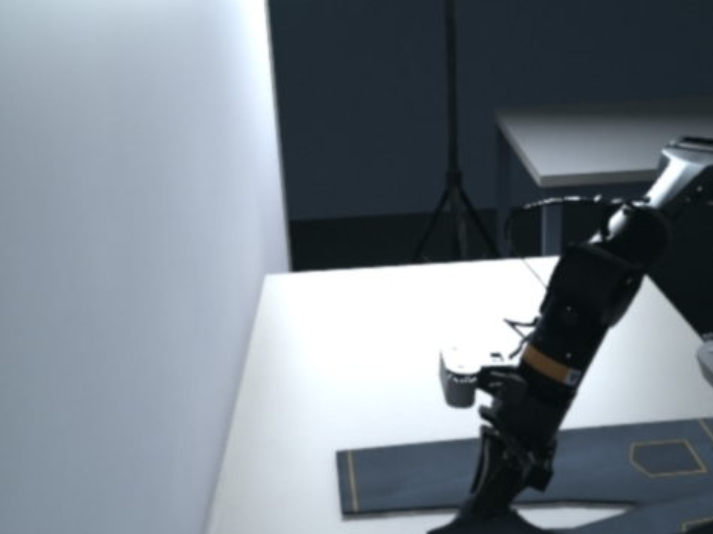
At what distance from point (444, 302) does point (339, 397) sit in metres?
0.33

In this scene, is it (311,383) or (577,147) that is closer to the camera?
(311,383)

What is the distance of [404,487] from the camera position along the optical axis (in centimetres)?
97.5

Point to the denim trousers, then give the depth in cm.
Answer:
[682,484], 94.5 cm

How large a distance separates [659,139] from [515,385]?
1.81m

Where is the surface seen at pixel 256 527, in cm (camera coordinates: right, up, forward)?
(-10.7, -27.8, 93.9)

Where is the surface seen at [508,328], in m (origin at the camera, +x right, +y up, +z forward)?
(0.236, -0.095, 1.336)

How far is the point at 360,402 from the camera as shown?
1.16m

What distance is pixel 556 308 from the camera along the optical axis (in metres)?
0.73

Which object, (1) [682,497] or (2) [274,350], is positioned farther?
(2) [274,350]

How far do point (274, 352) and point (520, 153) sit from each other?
126.8 cm

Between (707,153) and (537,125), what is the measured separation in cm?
175.5

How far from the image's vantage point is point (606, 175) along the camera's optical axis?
2.09 meters

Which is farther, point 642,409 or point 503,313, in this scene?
point 503,313

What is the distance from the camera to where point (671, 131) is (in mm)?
2414

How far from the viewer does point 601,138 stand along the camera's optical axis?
2.40 m

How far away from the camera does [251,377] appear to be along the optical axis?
124.3 centimetres

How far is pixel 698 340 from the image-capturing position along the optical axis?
1.26 metres
